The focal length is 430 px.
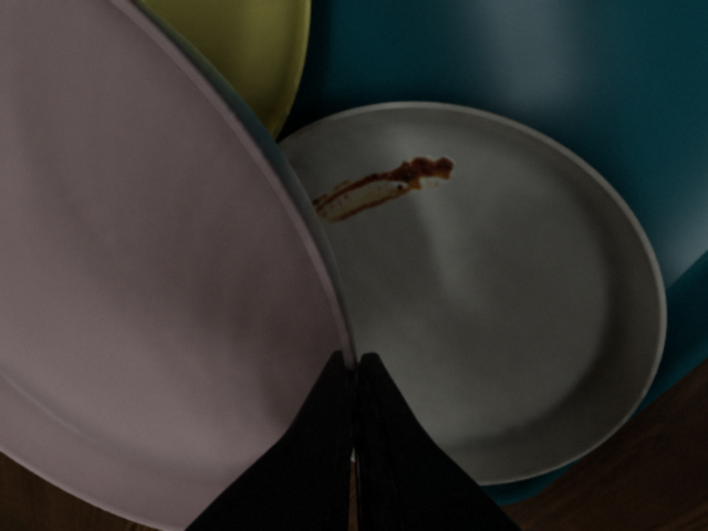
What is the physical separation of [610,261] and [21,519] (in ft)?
2.090

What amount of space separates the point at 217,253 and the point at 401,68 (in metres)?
0.100

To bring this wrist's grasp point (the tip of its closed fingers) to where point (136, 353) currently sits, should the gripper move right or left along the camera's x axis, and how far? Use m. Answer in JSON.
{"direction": "left", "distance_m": 0.070}

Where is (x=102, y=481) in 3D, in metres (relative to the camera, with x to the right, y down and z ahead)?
(-0.098, 0.084, 0.167)

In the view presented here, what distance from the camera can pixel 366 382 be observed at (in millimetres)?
82

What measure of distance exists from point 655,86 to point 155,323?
0.568ft

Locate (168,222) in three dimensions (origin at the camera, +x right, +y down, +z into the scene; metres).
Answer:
(-0.046, -0.011, 0.106)

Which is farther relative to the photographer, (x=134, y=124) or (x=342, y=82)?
(x=342, y=82)

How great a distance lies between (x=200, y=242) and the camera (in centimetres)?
10.6

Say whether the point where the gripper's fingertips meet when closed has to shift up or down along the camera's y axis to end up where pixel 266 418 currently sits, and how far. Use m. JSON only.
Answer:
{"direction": "down", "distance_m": 0.023}

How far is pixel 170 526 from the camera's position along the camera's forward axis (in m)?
0.153

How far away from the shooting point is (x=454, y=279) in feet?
0.603

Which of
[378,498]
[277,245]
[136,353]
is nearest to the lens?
[378,498]

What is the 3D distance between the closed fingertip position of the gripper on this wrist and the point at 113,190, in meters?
0.075

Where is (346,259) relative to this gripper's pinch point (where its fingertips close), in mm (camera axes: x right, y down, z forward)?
(-3, -28, 98)

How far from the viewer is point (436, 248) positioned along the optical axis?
7.08 inches

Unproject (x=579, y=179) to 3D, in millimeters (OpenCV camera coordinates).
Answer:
(76, -29, 144)

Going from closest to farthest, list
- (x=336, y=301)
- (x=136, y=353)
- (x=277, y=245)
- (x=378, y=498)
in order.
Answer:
(x=378, y=498), (x=336, y=301), (x=277, y=245), (x=136, y=353)

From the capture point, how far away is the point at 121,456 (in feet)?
0.562

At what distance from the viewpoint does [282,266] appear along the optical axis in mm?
102

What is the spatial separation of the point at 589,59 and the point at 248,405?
0.511 ft

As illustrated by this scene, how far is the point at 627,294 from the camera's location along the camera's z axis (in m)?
0.161

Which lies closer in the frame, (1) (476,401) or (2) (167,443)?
(2) (167,443)

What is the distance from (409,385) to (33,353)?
162mm

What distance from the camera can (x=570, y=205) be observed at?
0.157 m

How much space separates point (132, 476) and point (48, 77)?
0.475 ft

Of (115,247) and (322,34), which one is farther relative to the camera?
(322,34)
